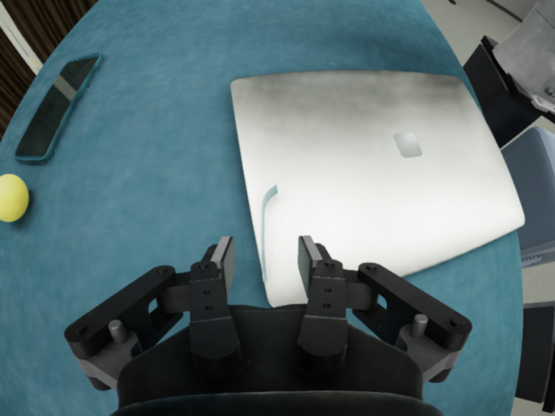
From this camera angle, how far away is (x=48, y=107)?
22.4 cm

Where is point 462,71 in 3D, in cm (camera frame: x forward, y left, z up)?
(28.9, -28.6, 21.2)

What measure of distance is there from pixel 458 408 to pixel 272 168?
0.946 feet

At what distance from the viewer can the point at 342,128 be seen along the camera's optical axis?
0.22 metres

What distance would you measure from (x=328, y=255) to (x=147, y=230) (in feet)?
0.48

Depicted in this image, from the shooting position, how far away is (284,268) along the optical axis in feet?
0.59

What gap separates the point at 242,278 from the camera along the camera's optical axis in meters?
0.19

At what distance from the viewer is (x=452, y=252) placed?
18.9 centimetres

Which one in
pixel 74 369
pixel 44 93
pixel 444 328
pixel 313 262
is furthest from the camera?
pixel 44 93

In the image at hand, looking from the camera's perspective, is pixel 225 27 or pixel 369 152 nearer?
pixel 369 152

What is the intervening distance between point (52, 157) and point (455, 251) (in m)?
0.43

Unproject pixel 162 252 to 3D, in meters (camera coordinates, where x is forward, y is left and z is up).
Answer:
(0.189, 0.091, -0.035)

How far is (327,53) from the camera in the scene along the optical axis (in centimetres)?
27.0

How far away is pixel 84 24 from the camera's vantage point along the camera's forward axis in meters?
0.30

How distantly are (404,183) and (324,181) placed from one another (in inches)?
2.86

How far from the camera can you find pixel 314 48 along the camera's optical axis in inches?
10.70

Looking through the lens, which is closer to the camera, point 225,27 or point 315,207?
point 315,207
